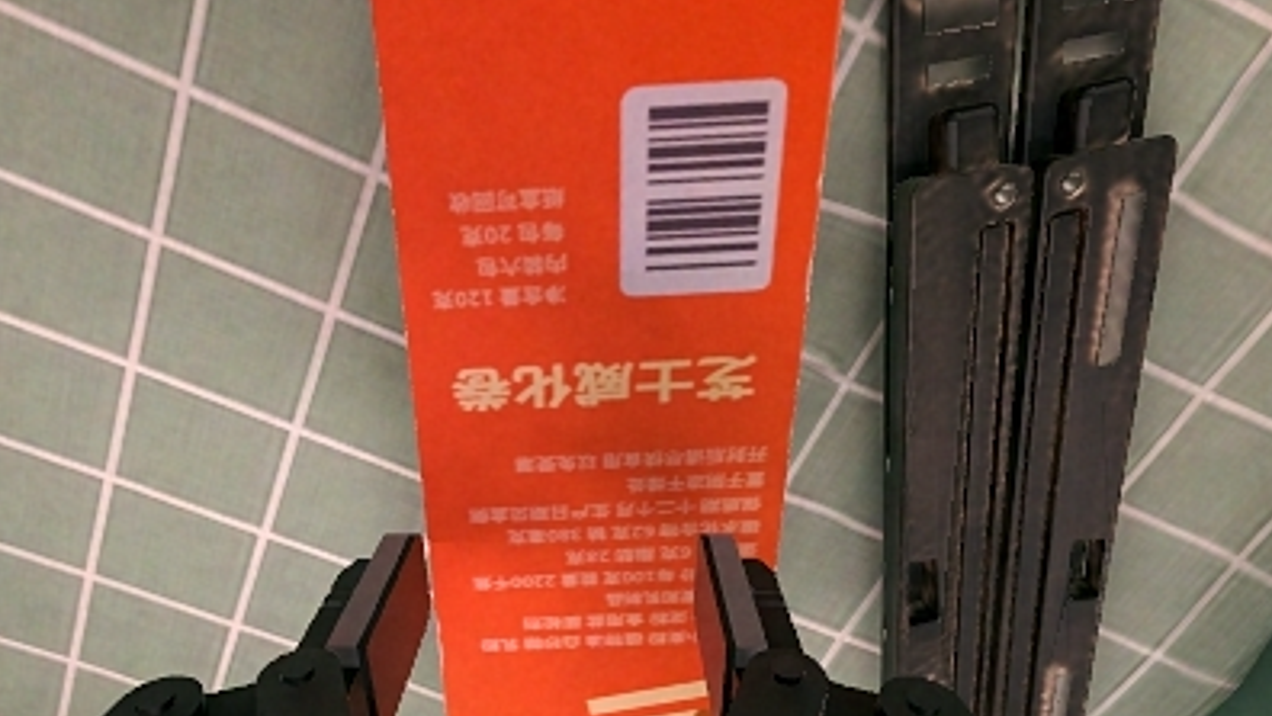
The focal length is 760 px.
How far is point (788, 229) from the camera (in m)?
0.148
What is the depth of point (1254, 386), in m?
0.211
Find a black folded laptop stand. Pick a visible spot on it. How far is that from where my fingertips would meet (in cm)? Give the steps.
Where the fingertips would meet: pixel (560, 579), depth ≈ 15.7 cm
Black folded laptop stand: pixel (1003, 364), depth ≈ 19.5 cm
Forward = object depth - fingertip depth = 19.5 - 15.7 = 3.8 cm
Right of the fingertips ≈ 11.1 cm
Down from the fingertips ≈ -4.8 cm
Straight-line distance = √(forward² + right² + down²) = √(3.8² + 11.1² + (-4.8)²) = 12.7 cm
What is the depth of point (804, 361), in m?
0.209
